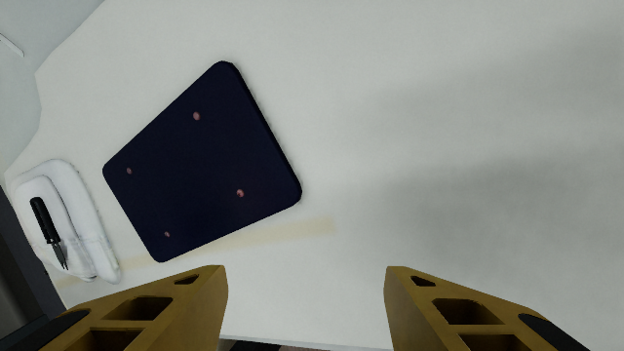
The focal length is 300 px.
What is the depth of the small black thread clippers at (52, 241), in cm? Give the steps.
Real size ~ 9.6 cm
Endpoints: (33, 197), (64, 266)
Size in pixels = sqrt((64 - 33)**2 + (266 - 197)**2) = 76 px
Depth = focal length * real size / size in pixels = 300 * 9.6 / 76 = 37.9 cm
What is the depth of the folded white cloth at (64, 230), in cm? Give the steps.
Real size ~ 16.3 cm
Endpoints: (36, 166), (87, 282)
Size in pixels = sqrt((87 - 36)**2 + (282 - 166)**2) = 127 px
Depth = focal length * real size / size in pixels = 300 * 16.3 / 127 = 38.5 cm
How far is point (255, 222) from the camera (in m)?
0.251
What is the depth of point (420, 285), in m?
0.082
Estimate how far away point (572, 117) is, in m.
0.145
